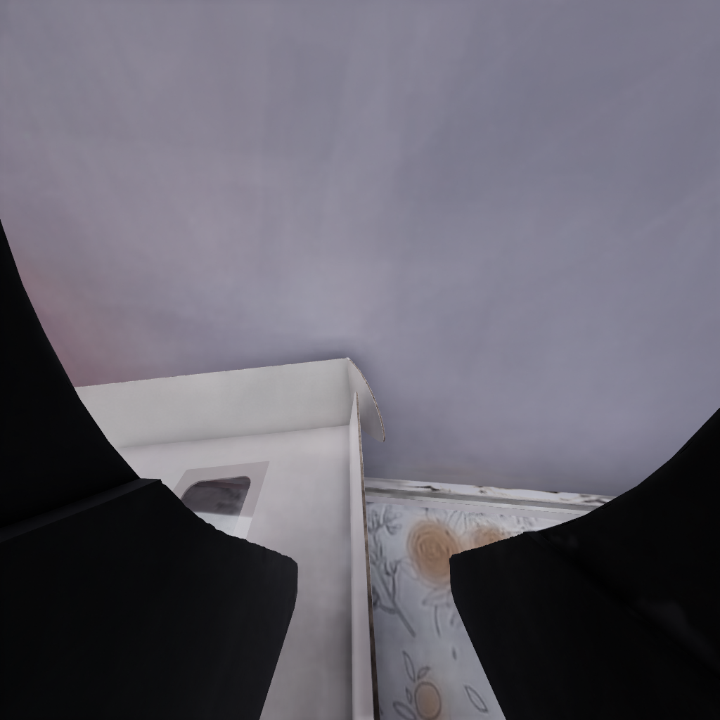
Q: By how much, and which way, is the spot at pixel (377,592) off to the side of the gripper? Tell me briefly.
A: Approximately 7mm right.
Q: How far off is the spot at pixel (364,532) from the fingertips in each gripper direction? Answer in a sentence.
A: Go 3mm left, 2mm up and 6mm forward.
Q: Would moving the gripper 170mm in its pointing direction leave it still before the spot at pixel (440,516)? Return a boolean.
A: False
Q: Depth reading at the spot at pixel (377,592)? Answer in a sentence.
A: Its depth is about 154mm.
Q: Looking at the gripper, is the spot at pixel (440,516) off to its left or its right? Answer in a sentence.
A: I'd say right.
